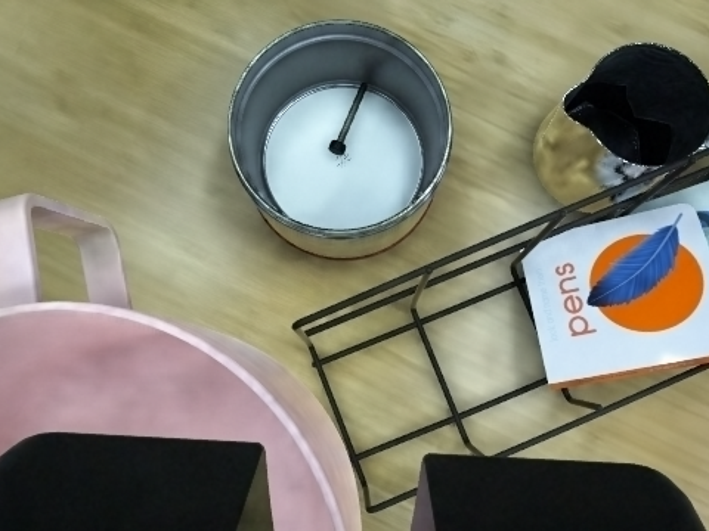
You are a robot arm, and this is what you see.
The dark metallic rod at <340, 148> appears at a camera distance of 38.3 cm.
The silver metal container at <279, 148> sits 39.3 cm from the camera.
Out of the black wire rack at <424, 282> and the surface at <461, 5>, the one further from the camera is the surface at <461, 5>.
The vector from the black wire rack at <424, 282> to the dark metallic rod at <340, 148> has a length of 11.1 cm.
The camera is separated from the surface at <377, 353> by 39.9 cm.
